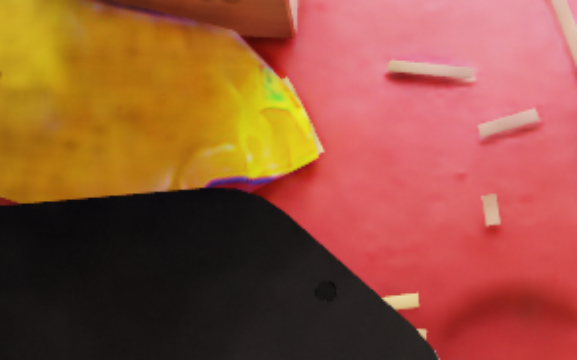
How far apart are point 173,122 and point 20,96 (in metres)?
0.116

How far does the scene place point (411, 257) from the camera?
1.170m

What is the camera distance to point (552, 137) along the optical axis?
1.172 meters

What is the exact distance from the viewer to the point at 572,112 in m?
1.174

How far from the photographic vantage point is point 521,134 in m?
1.179

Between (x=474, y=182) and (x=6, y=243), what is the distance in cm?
38.3

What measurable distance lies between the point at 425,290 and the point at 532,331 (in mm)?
87

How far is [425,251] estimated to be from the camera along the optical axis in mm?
1169

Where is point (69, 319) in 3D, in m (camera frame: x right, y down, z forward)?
(-0.132, 0.084, 0.938)

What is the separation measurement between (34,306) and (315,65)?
37.9 cm

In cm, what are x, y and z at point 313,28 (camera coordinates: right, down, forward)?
(2.1, -12.2, 124.6)

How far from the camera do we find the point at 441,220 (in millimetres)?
1174

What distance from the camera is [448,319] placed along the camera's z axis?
1.149m

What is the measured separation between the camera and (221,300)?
0.919m

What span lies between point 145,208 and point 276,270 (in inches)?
3.69

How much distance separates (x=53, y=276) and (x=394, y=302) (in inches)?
12.06

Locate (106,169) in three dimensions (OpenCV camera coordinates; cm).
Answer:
(-13.7, -0.8, 117.1)

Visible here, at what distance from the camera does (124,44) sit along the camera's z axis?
1.201m
